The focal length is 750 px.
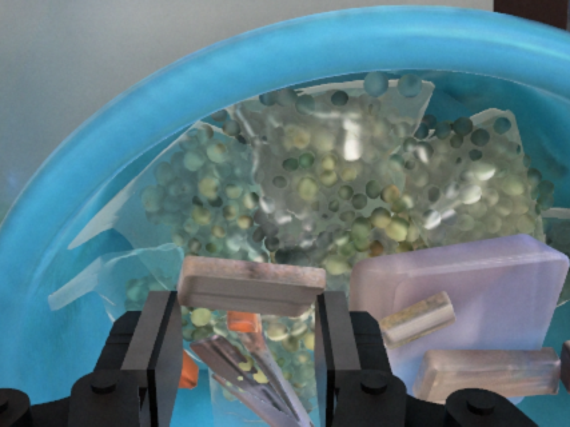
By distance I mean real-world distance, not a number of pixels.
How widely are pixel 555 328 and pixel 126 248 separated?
18.5cm

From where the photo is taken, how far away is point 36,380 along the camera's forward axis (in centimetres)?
25.1

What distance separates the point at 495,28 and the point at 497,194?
0.080 meters

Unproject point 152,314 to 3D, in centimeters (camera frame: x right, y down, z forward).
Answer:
(-2.9, 2.2, 16.4)

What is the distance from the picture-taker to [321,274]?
0.172m

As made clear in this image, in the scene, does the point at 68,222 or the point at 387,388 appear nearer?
the point at 387,388

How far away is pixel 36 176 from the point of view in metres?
0.196

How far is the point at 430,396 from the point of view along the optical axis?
27.6 cm

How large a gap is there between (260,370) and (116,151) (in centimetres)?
12.2

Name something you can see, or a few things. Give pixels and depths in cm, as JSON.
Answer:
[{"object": "grey-brown rectangular block", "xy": [215, 282], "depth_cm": 16.8}, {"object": "grey orange utensil", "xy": [286, 407], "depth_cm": 29.3}, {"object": "pea bag", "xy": [208, 212], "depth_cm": 25.4}, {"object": "small rectangular block", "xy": [398, 332], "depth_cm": 25.1}]

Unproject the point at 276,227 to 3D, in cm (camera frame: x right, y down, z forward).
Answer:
(-0.3, 0.5, 25.5)

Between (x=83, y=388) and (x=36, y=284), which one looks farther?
(x=36, y=284)

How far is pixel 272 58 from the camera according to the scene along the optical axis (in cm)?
18.1

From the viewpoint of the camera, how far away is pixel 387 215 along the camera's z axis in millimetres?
247

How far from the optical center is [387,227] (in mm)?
250

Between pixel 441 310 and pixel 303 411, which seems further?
pixel 303 411

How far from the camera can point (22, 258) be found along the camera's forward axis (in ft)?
0.674

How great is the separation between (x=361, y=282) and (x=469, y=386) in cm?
6.7
